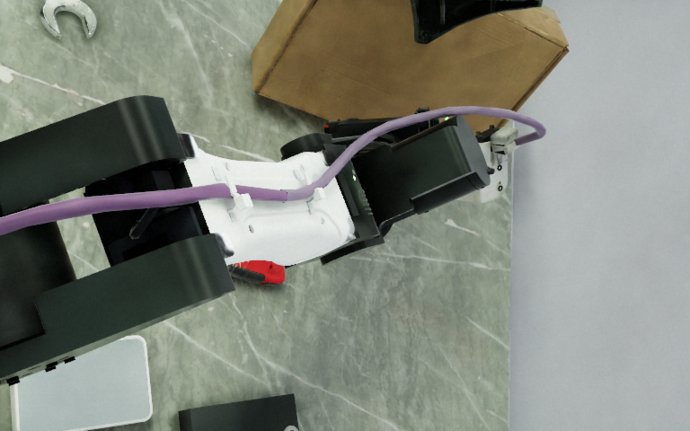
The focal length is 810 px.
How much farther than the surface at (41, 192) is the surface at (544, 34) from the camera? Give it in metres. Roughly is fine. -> 0.46
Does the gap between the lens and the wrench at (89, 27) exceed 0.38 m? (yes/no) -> Yes
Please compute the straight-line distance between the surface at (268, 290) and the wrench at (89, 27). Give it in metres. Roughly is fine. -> 0.29
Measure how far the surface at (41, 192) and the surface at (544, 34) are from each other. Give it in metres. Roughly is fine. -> 0.59
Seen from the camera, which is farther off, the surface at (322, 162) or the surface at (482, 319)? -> surface at (482, 319)
